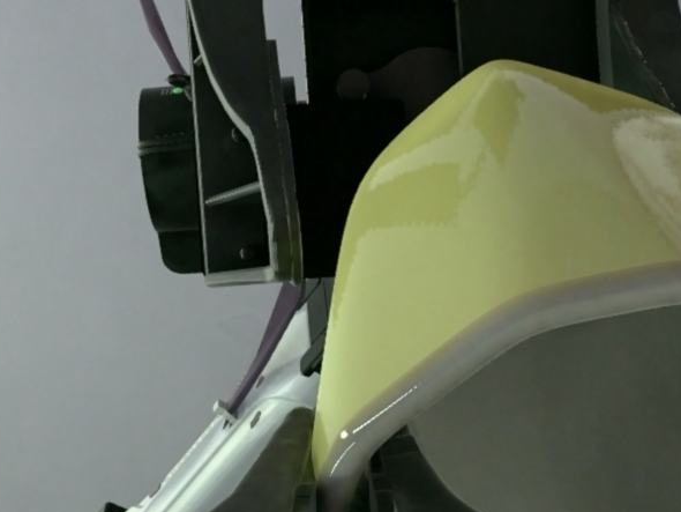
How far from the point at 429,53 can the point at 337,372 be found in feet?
0.626

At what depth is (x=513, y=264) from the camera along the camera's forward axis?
0.351 ft

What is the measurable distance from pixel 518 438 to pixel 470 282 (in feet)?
0.291

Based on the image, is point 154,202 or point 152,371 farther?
point 152,371

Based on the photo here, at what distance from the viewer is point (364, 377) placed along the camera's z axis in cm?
11.4

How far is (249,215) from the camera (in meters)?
0.274

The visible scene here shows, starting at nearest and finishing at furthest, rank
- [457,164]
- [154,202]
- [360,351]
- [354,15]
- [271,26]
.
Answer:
[360,351]
[457,164]
[354,15]
[154,202]
[271,26]

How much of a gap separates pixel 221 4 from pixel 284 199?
8.0cm

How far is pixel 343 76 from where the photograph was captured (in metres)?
0.287

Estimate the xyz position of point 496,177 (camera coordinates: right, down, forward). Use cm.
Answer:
(2.1, -1.0, 13.0)

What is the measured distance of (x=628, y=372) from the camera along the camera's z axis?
19.5 cm

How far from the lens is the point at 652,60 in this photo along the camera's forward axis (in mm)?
247

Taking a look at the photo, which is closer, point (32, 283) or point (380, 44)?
point (380, 44)

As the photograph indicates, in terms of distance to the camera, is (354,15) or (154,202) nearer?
(354,15)

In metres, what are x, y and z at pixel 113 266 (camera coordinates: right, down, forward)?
(-0.184, 0.008, 0.798)

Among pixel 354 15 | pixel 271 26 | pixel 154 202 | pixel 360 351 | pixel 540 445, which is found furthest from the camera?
pixel 271 26

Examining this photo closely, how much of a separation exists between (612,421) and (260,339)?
25.14 inches

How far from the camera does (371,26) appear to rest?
30.1cm

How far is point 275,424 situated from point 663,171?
1.031 ft

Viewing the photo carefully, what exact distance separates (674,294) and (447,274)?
0.093 ft

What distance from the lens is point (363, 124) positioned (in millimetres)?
281

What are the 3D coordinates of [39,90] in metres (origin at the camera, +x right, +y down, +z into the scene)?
(-0.233, -0.128, 0.762)

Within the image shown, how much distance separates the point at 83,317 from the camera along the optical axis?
808 millimetres
